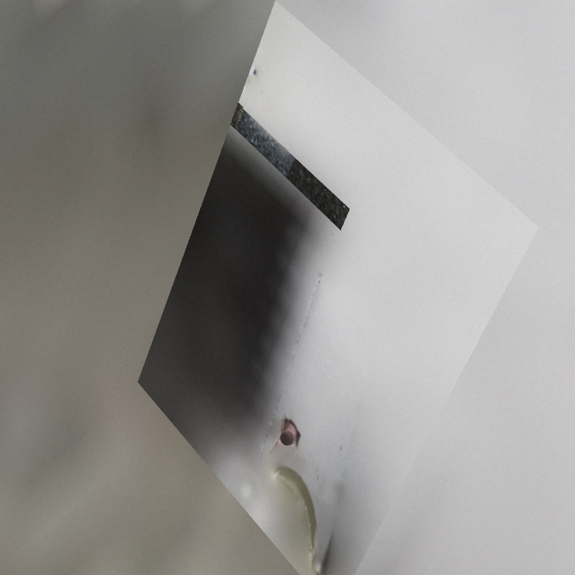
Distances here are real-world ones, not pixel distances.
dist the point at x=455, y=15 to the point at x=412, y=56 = 0.6 feet
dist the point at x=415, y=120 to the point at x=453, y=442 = 2.7 feet
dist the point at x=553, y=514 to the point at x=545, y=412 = 0.8 feet
